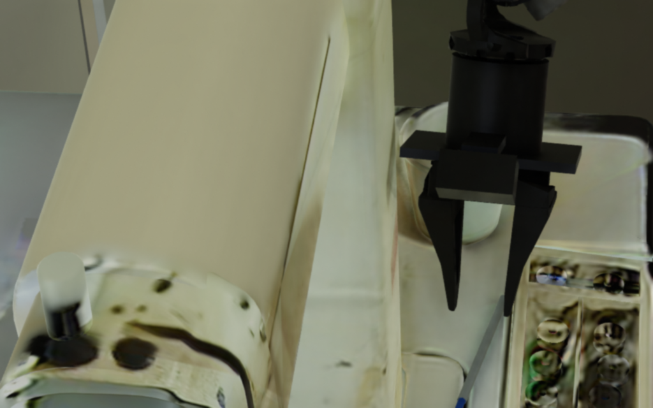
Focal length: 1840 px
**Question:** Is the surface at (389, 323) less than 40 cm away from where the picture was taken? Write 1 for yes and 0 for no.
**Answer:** 0

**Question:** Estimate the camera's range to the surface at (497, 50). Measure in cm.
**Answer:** 104.5

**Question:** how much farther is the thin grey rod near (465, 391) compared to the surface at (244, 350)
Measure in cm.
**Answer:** 52.0

